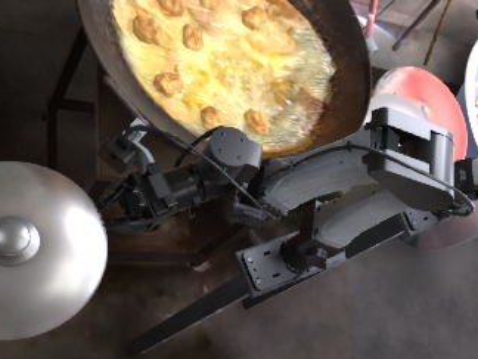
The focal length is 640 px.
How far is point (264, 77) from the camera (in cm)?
139.9
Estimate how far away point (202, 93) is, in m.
1.288
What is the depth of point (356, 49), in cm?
147.7
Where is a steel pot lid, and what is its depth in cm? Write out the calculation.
Position in the image: (30, 228)
Edges: (25, 162), (25, 338)
Apparent size = 338 − 162 = 176 px
True size ≈ 20.9 cm
Depth = focal length × true size / apparent size = 640 × 20.9 / 176 = 76.0 cm
